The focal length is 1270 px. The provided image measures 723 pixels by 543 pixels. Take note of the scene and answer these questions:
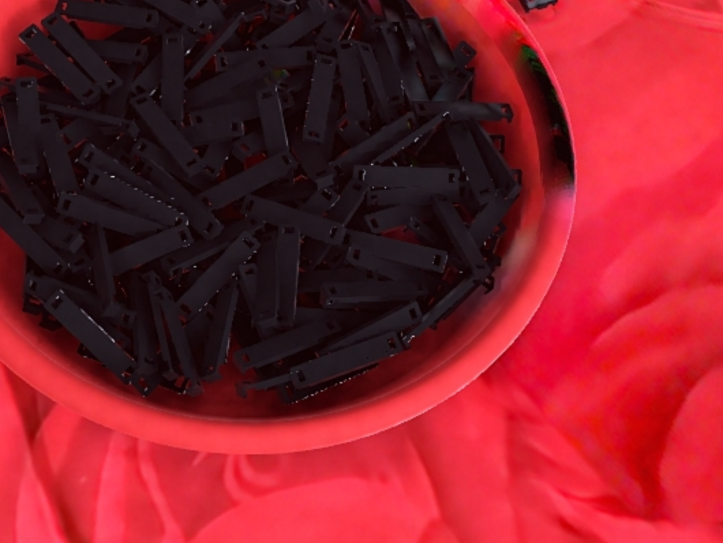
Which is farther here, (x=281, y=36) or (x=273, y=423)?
(x=281, y=36)

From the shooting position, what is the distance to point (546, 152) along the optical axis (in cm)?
51.2

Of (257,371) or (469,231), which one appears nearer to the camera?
(257,371)

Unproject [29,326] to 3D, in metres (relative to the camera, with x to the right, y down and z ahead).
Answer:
(-0.124, 0.021, 0.475)

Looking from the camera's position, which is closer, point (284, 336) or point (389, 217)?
point (284, 336)

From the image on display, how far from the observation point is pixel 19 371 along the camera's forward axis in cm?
44.5

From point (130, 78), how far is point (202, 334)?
11.7 cm

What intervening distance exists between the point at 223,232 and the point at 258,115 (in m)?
0.055

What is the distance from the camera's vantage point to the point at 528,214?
511 mm

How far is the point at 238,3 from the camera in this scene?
1.784ft

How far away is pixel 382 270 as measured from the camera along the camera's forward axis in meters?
0.487

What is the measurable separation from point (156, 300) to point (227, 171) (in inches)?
2.90

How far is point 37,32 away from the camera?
20.33 inches

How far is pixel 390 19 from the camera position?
54.1 cm

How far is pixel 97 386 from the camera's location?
0.454 metres

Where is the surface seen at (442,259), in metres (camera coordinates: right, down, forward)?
(0.031, -0.004, 0.486)

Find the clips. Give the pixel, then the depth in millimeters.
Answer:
(157, 98), 525 millimeters
